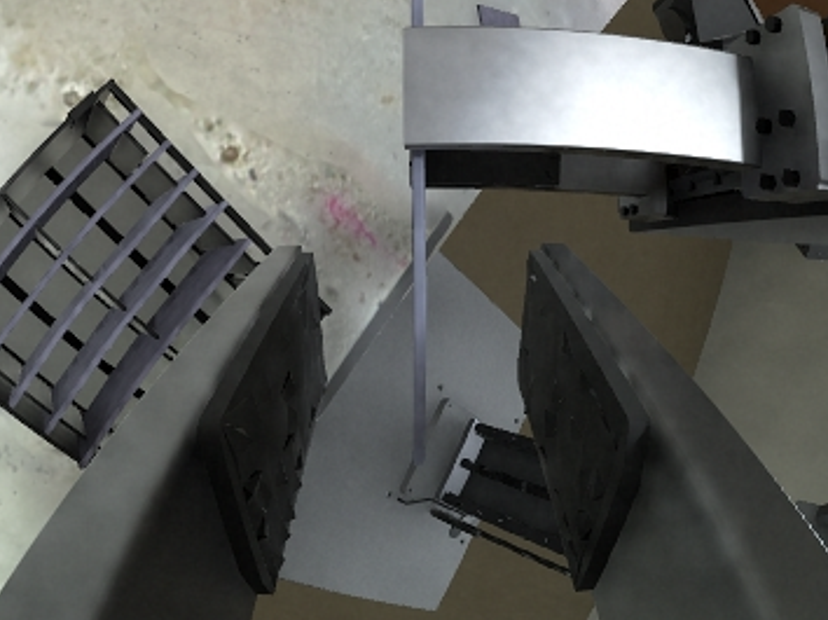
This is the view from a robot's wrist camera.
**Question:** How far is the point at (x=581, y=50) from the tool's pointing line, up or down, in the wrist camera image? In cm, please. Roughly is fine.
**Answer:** up 4

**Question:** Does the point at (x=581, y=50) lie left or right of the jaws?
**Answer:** right

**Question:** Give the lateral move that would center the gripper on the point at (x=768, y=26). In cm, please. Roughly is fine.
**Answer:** right 7

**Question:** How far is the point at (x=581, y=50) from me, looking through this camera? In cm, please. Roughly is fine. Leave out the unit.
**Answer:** 9

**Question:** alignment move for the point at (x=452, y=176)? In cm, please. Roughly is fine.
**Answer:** right 1 / up 1

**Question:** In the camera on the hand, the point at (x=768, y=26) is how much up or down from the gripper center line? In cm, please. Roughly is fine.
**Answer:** up 6

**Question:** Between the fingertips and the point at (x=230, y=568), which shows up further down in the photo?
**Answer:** the point at (x=230, y=568)

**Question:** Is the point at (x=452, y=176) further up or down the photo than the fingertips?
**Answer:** up

